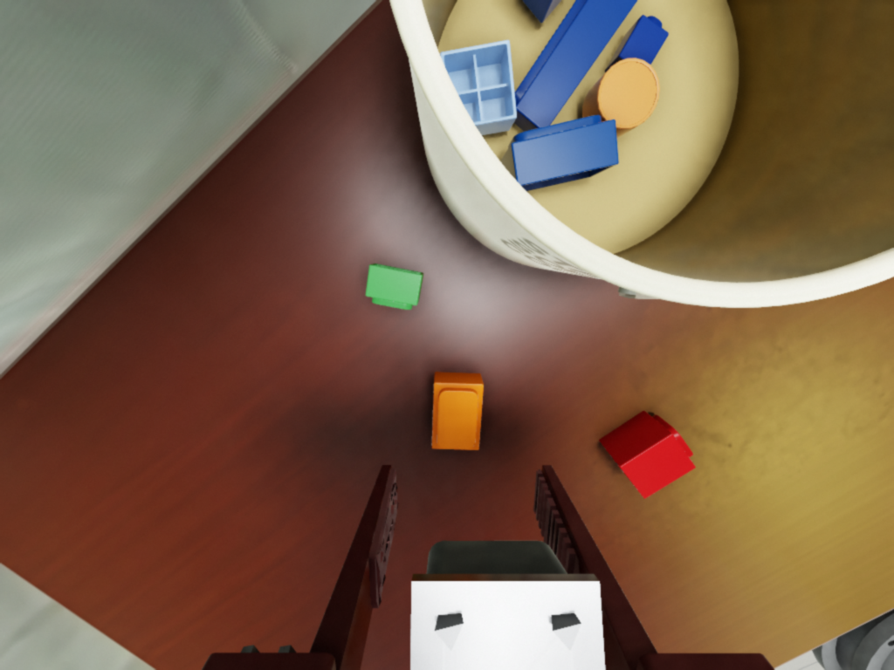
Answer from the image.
Right now, the spot at x=355, y=167 is 18.4 centimeters from the gripper tips.
In the pointing direction, the distance still to close between the jaws and the orange toy brick @ x=455, y=416 is 7.0 centimeters.
Counting only the direction the gripper points, the green toy brick @ x=399, y=288 is ahead of the jaw tips by 7.8 centimeters.
Taken left-right from the claw, the green toy brick @ x=399, y=288 is located 3.7 centimeters to the left.
Laterally, the red toy brick @ x=664, y=450 lies away from the gripper tips by 12.8 centimeters to the right.
The left/right gap between the gripper fingers and the orange toy brick @ x=455, y=416 measures 0.3 centimeters to the left.
Along its own axes, the gripper should go toward the spot at x=769, y=322 by 20.5 centimeters to the right and 5.2 centimeters up.
